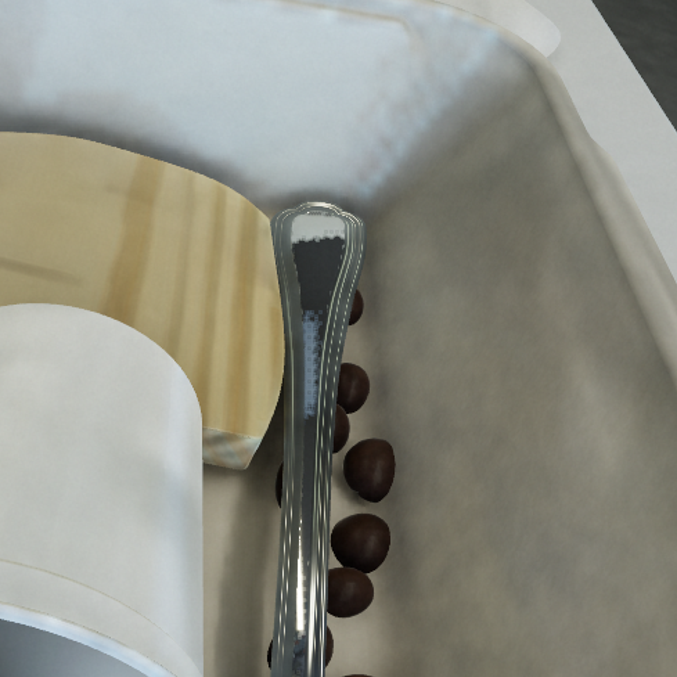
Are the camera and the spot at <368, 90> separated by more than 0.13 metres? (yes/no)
Yes.
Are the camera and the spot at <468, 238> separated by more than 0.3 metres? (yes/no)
No.
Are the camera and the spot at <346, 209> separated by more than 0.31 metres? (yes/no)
No.
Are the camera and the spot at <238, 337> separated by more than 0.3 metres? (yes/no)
No.
